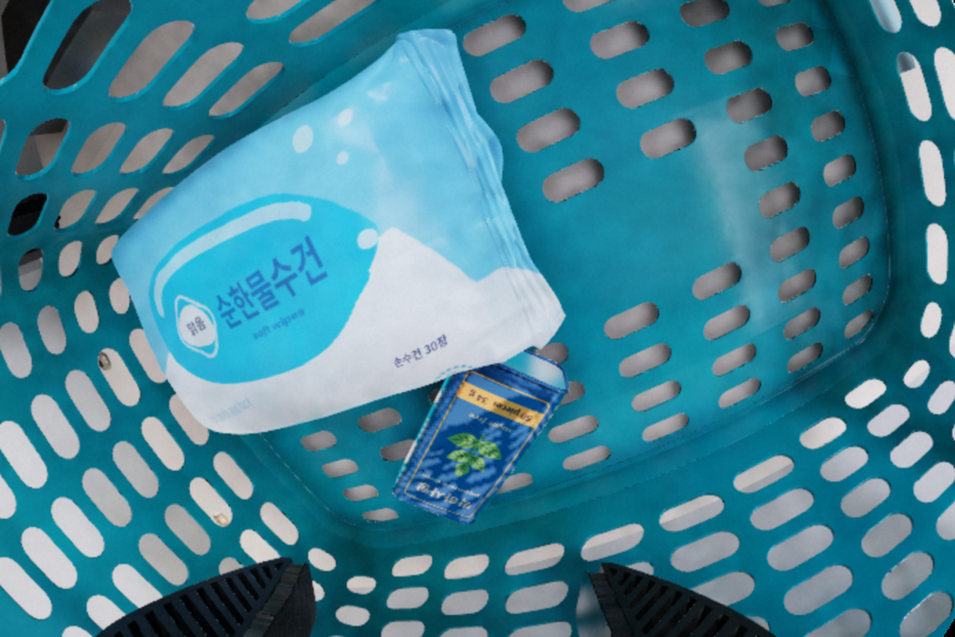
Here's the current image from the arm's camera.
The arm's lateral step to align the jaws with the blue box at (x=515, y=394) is 2.3 centimetres right.
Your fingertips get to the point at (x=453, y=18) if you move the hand 0.2 centimetres right, 17.3 centimetres up and 1.1 centimetres forward.
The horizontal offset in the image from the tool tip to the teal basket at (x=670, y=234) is 7.7 centimetres right.
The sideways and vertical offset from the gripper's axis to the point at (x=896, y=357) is 19.9 centimetres right and 5.9 centimetres up.
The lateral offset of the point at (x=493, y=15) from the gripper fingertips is 1.5 centimetres right.
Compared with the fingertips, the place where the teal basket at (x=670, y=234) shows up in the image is higher.
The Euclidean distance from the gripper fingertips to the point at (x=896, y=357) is 20.8 centimetres.
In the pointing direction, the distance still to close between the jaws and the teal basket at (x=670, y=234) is 2.9 centimetres.
